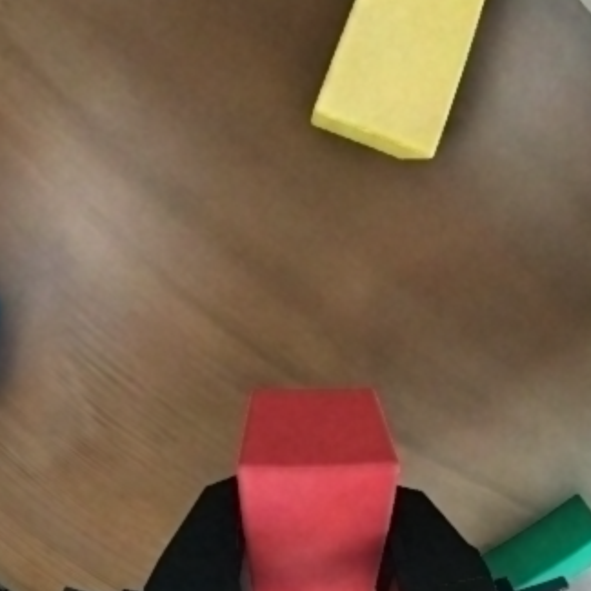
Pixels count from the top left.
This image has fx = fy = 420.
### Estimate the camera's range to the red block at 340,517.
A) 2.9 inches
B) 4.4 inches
A)

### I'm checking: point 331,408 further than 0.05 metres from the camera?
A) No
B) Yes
B)

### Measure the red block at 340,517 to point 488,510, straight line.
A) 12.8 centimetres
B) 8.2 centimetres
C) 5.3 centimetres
A)

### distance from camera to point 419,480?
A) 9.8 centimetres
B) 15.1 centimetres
B)

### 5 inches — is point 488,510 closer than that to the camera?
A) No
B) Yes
A)

